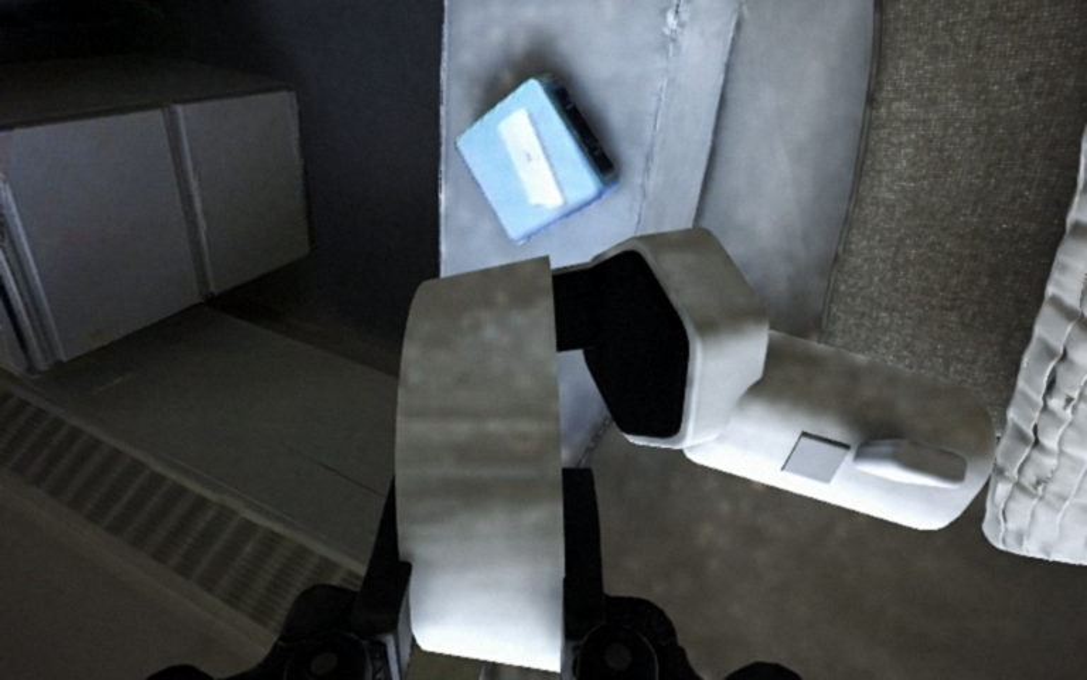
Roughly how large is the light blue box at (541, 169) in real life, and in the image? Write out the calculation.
Actual span ≈ 12.1 cm
Endpoints: (501, 101), (569, 216)
Apparent span = √((569 - 501)² + (216 - 101)²) = 134 px
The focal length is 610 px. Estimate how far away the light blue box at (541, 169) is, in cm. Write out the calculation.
Depth = focal length × actual span / apparent span = 610 × 12.1 / 134 = 55.1 cm
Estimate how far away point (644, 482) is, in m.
0.629
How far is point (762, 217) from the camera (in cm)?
63.6
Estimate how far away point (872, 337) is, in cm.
49.5
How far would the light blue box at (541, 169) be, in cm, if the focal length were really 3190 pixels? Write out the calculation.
Depth = focal length × actual span / apparent span = 3190 × 12.1 / 134 = 288.1 cm
